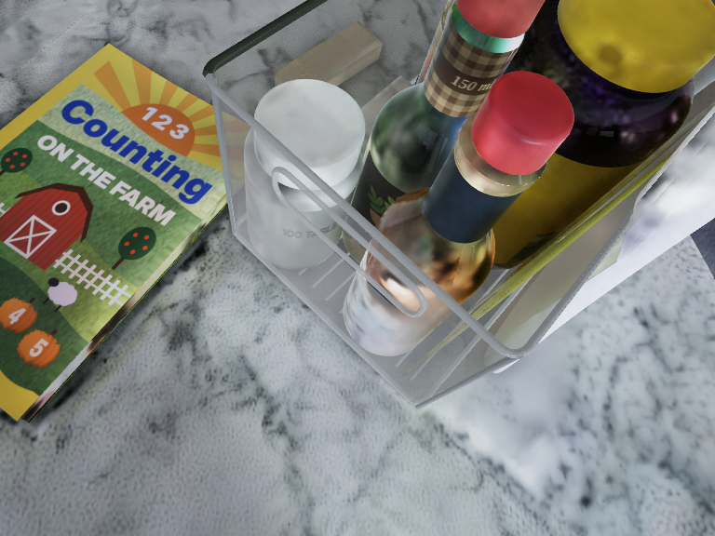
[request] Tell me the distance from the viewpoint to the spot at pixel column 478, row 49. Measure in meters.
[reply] 0.165 m
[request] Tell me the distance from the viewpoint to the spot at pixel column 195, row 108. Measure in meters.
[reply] 0.319 m
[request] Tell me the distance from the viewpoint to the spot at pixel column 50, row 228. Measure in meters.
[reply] 0.279 m
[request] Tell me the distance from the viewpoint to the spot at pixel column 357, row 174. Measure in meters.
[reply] 0.238 m
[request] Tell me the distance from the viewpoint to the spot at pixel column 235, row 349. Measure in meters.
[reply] 0.282 m
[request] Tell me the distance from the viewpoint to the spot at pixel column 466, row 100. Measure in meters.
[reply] 0.187 m
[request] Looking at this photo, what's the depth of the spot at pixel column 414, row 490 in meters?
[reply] 0.270 m
